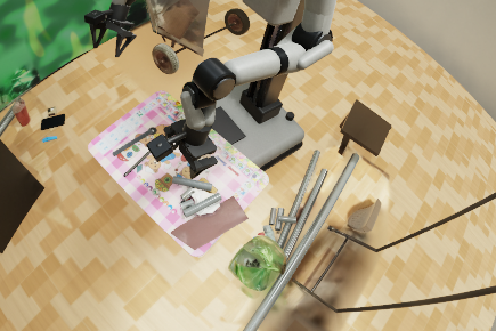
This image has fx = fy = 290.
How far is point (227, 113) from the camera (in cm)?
132.0
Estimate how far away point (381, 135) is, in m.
1.410
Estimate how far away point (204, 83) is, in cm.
48.4
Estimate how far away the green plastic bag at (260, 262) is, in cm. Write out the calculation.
Physical size ≈ 21.2 cm
Edges: (241, 281), (278, 245)
Size in the image = √((278 - 241)² + (281 - 245)²) = 52 px
Distance = focal length × physical size / size in the image = 290 × 21.2 / 52 = 118.2 cm
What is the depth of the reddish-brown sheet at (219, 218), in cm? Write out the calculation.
Physical size ≈ 24.0 cm
Edges: (181, 241), (241, 206)
Size in the image = √((241 - 181)² + (241 - 206)²) = 69 px
Distance = focal length × physical size / size in the image = 290 × 24.0 / 69 = 100.9 cm
